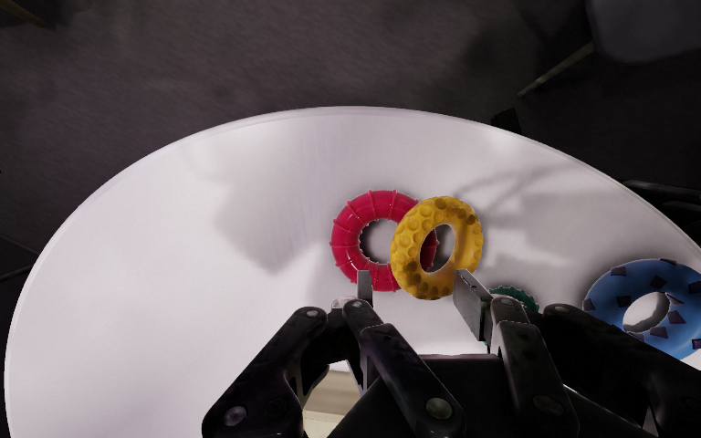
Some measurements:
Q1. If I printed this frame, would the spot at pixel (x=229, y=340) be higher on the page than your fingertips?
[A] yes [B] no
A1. [B] no

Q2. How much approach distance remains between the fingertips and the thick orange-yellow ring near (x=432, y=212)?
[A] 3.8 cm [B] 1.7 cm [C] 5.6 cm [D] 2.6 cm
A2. [C] 5.6 cm

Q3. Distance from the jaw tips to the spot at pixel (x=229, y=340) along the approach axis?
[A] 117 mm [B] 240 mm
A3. [A] 117 mm

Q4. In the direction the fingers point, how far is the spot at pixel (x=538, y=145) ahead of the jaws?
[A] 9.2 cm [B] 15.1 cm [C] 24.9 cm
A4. [A] 9.2 cm

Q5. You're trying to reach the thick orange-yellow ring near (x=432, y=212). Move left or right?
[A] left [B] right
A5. [B] right

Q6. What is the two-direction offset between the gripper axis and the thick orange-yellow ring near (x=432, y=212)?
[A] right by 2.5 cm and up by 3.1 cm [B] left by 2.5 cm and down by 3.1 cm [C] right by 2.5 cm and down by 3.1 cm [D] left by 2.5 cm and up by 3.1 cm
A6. [A] right by 2.5 cm and up by 3.1 cm

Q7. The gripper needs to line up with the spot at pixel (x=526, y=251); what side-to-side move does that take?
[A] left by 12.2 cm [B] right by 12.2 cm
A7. [B] right by 12.2 cm

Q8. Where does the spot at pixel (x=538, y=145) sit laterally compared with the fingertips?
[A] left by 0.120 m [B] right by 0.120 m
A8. [B] right by 0.120 m

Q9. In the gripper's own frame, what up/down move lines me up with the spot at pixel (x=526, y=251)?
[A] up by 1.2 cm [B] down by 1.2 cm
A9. [B] down by 1.2 cm

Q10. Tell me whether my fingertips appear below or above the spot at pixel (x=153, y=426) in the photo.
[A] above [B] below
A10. [A] above

